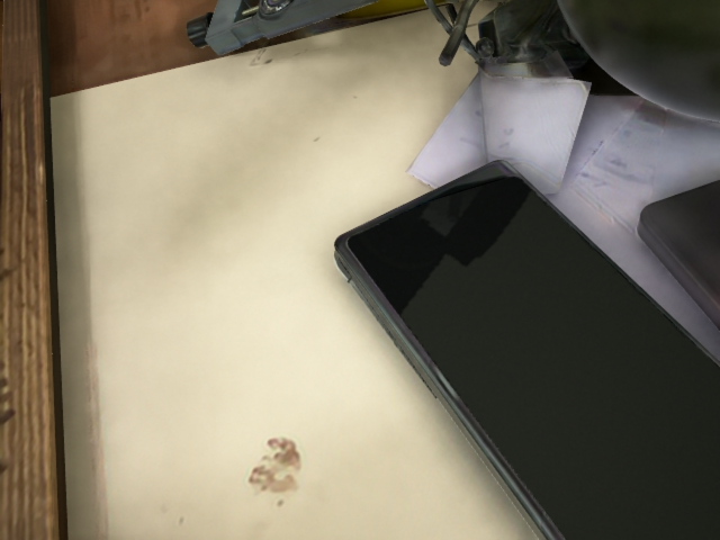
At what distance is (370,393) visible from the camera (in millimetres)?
258

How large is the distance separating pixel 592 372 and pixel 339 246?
0.10 meters

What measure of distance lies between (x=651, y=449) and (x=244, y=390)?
130mm

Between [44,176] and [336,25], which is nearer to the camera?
[44,176]

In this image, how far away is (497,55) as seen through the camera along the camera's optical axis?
36.5 cm

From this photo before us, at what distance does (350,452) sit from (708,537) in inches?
4.10

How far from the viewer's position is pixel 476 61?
0.34m

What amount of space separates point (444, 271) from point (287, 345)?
0.06m

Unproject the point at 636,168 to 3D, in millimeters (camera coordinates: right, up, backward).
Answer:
(113, 42, -315)

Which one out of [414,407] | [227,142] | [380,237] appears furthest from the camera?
[227,142]

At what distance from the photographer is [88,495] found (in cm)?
24.2

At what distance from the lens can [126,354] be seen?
0.904 feet

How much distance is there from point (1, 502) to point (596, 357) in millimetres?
187

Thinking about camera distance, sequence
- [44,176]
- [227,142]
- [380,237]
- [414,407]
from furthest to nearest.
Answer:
[227,142], [44,176], [380,237], [414,407]

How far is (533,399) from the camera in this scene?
23.5cm

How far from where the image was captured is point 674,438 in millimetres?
221

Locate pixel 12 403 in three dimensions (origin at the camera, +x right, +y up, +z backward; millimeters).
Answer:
(-114, -44, -252)

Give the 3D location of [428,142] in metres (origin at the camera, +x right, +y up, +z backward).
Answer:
(0.029, 0.055, -0.330)

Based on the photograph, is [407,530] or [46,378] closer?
[407,530]

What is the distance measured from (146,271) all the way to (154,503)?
9.7cm

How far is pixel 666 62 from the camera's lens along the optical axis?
0.896 ft

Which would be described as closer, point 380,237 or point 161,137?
point 380,237

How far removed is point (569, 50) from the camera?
36.3cm
